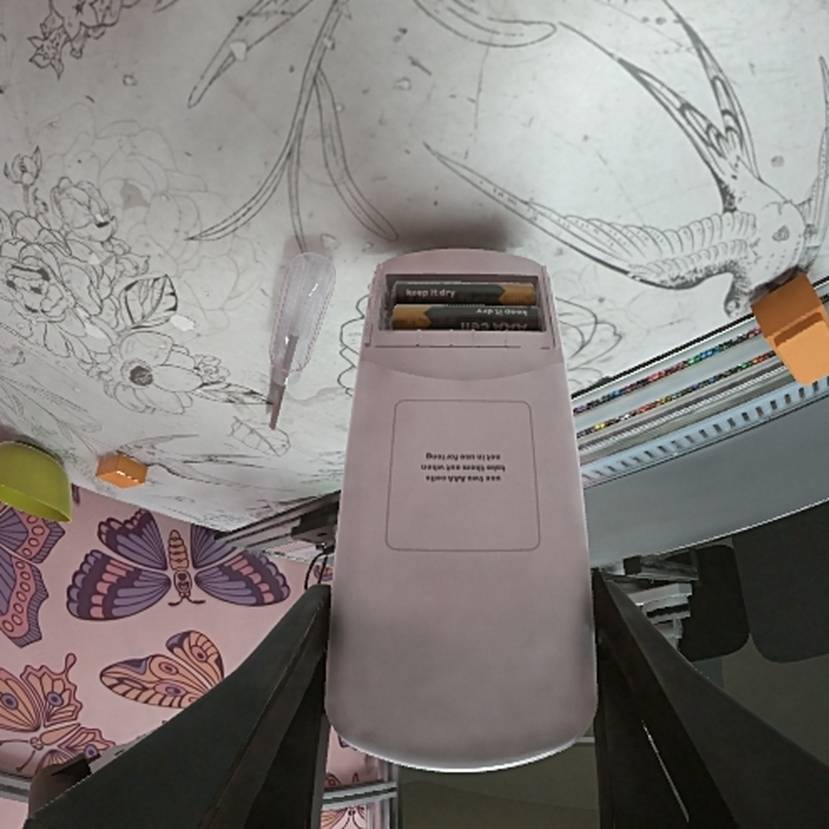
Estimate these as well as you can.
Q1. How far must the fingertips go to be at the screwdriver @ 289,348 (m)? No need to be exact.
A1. Approximately 0.12 m.

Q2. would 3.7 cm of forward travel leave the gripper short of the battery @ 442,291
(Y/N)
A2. Y.

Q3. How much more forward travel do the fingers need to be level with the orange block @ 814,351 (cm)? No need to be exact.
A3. Approximately 10 cm.

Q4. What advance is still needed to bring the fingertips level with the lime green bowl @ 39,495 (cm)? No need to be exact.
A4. Approximately 14 cm.

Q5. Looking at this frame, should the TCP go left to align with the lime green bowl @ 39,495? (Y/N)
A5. Y.

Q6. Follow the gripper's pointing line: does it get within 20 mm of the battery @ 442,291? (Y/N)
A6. N.

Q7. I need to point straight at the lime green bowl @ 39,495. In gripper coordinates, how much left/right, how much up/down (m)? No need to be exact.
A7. Left 0.35 m, down 0.12 m.

